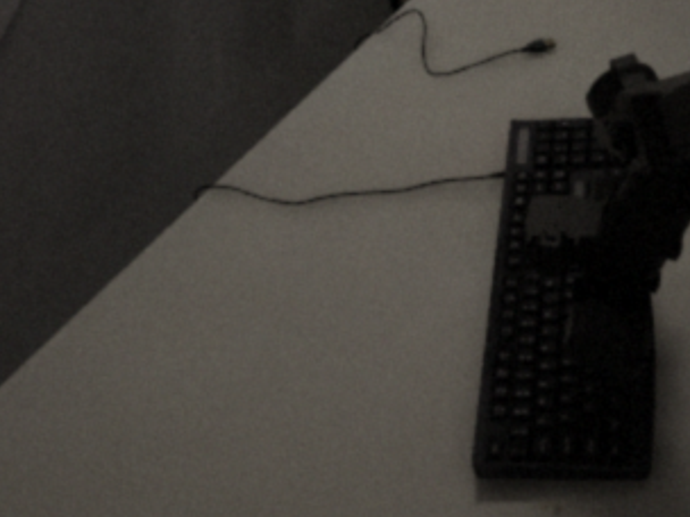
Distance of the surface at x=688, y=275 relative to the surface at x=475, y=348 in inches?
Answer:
8.2 in
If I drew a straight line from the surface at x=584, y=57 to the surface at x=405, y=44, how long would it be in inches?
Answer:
9.4 in
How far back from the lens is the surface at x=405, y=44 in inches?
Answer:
50.7 in
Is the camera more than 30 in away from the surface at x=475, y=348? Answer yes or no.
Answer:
yes
